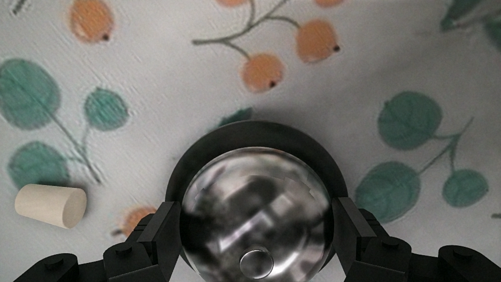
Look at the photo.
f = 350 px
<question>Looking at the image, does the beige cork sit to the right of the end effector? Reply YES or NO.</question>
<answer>NO</answer>
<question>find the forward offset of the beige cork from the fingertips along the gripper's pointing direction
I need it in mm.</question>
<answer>About 17 mm</answer>
